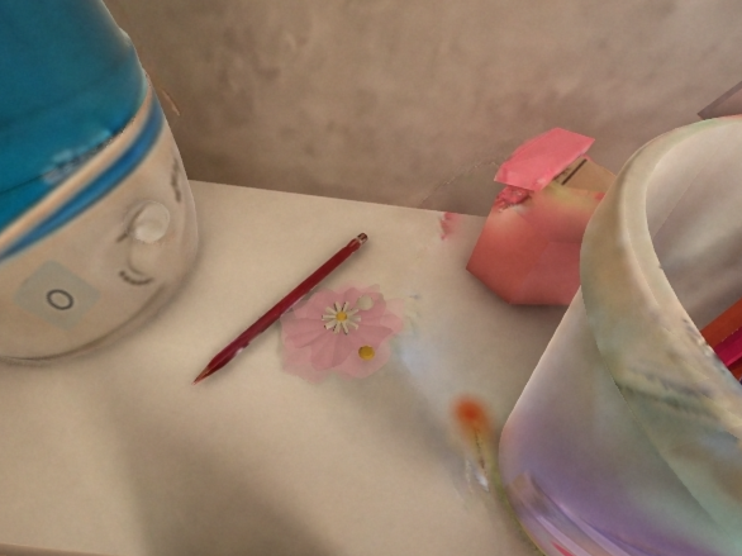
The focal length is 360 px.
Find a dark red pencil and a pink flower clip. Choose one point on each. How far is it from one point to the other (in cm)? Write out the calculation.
Dark red pencil: pixel (282, 304), depth ≈ 23.5 cm
Pink flower clip: pixel (356, 343), depth ≈ 21.7 cm
Gap in the image plane ≈ 5.3 cm
Depth gap = 23.5 - 21.7 = 1.8 cm
Straight-line distance = √(gap in the image plane² + depth gap²) = √(5.3² + 1.8²) = 5.6 cm
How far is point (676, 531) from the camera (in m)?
0.081
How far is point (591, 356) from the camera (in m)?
0.097
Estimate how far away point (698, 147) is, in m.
0.111
